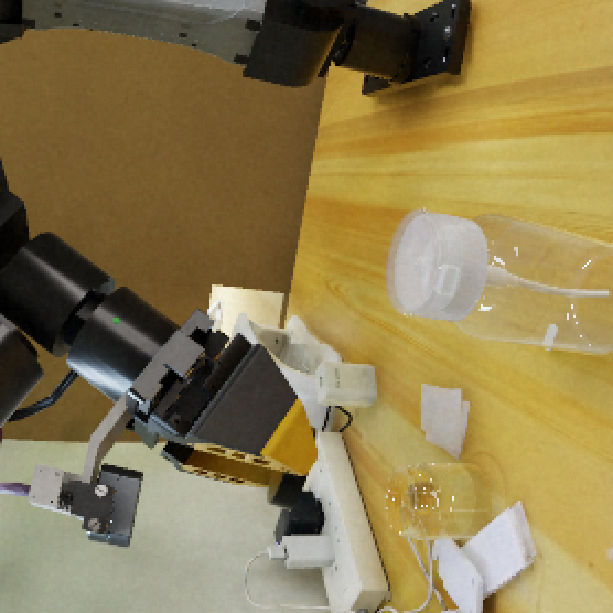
Using depth, how far is the surface at (206, 484) from the surface at (40, 124), in cm? Just the number.
=> 51.9
Using depth, how far is the surface at (292, 272) from the surface at (153, 461), in cm? Just the number.
=> 32.6
Using depth, how far is the surface at (162, 574) from the surface at (254, 109), in cm? Just the number.
=> 59.6
